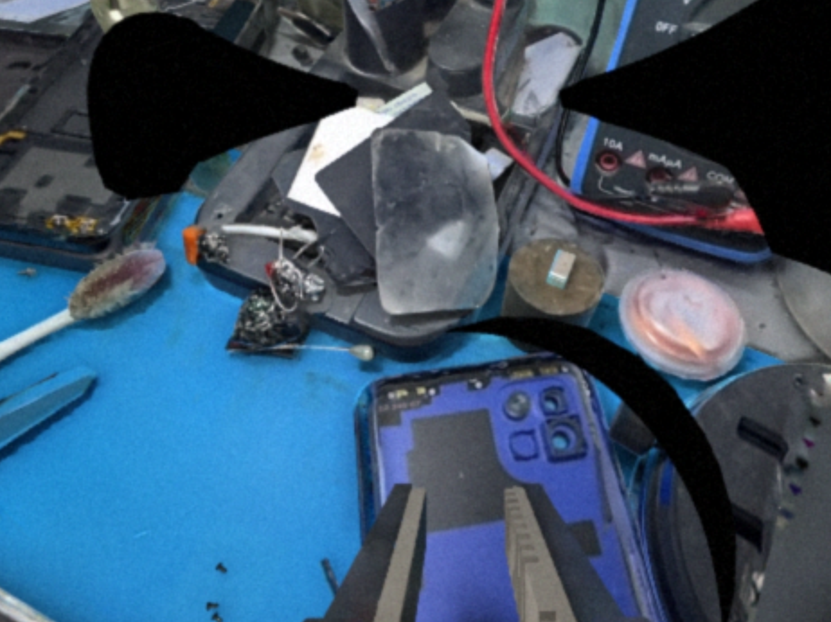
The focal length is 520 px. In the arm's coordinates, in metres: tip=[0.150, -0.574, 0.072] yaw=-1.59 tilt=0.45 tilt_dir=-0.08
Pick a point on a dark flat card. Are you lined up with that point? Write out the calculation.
Dark flat card: at (353, 268)
Spot straight below the gripper: (457, 541)
Gap right in the picture ~ -0.038 m
Gap up in the picture ~ 0.082 m
Picture right, in the arm's axes = (cos(yaw), sin(yaw)) = (cos(-1.59), sin(-1.59)) = (-0.019, -1.000)
Picture up, in the arm's axes = (-sin(yaw), cos(yaw)) = (1.000, -0.019)
Move = gap right * picture right + gap up * picture up = -0.038 * (-0.019, -1.000) + 0.082 * (1.000, -0.019) = (0.083, 0.036) m
New position = tip + move = (0.150, -0.574) + (0.083, 0.036) = (0.233, -0.538) m
Distance to move = sqrt(0.083**2 + 0.036**2) = 0.090 m
Lined up (within 0.02 m)? 0.090 >= 0.02, so no
